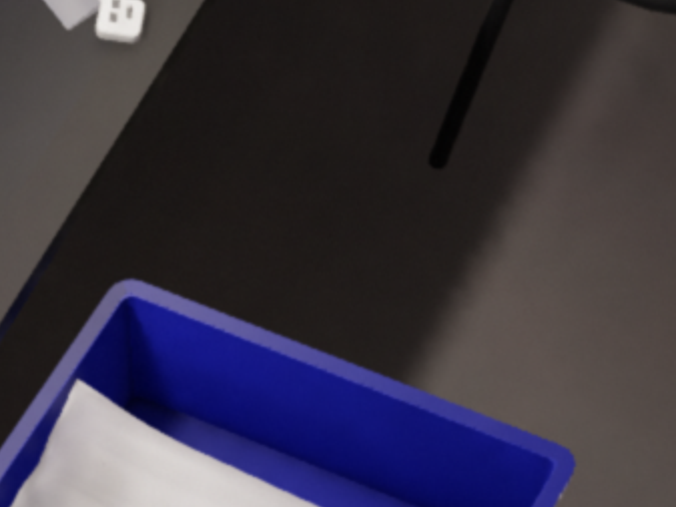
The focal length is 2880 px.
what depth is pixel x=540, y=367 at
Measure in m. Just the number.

3.03

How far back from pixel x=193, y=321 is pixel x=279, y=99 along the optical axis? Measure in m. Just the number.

0.86

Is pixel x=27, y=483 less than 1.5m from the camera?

no

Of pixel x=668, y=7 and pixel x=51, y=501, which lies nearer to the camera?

pixel x=51, y=501

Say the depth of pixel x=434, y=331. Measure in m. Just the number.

3.05

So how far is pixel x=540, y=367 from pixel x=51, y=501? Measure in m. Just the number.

0.93

